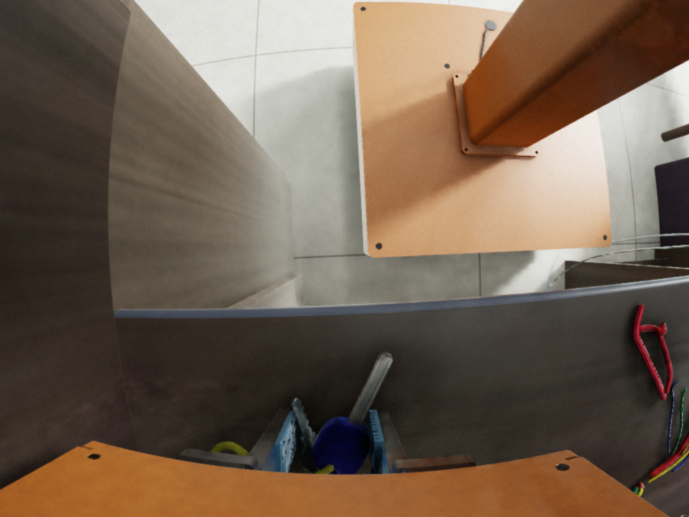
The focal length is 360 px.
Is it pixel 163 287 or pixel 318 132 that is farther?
pixel 318 132

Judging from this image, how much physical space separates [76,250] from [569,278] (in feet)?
3.603

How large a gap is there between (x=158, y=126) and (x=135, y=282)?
0.124m

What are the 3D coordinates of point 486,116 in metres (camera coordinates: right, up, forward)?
(0.241, 0.241, 0.552)

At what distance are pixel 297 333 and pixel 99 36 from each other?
8.46 inches

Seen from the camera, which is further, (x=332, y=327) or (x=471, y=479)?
(x=332, y=327)

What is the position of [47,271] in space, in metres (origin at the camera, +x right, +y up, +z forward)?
(-0.142, -0.006, 0.133)

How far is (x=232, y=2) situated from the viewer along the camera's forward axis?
927 millimetres

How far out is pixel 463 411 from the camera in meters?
0.187

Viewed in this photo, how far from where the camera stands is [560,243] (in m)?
0.669

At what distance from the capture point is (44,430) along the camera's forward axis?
11.4 cm

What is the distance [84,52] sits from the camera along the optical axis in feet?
0.478

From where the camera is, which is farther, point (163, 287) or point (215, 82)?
point (215, 82)

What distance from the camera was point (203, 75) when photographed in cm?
93.5

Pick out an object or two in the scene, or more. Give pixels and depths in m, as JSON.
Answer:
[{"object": "keys", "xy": [333, 439], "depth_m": 0.163}, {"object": "multicolored braided strap", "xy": [679, 452], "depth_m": 0.177}, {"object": "red lanyard", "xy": [640, 310], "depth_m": 0.179}]

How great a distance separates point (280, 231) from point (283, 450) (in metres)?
0.659

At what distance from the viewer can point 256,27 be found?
92.9cm

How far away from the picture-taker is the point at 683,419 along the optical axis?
18.6 centimetres
